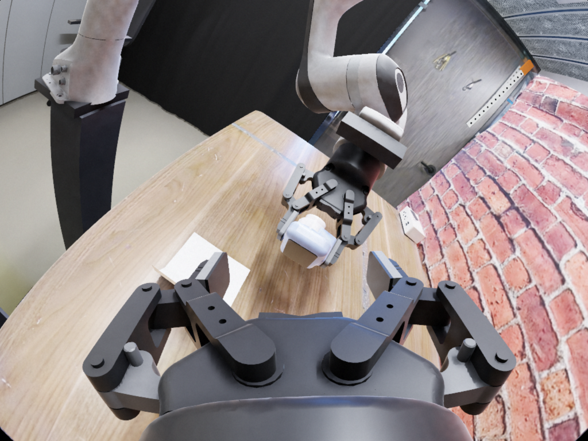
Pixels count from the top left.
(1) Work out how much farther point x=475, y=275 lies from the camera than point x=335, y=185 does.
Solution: 22 centimetres
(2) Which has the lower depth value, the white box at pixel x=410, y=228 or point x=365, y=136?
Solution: point x=365, y=136
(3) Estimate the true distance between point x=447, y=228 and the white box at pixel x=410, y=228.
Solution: 13 centimetres
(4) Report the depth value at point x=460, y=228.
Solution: 69 centimetres
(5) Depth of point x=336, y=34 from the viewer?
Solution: 148 centimetres
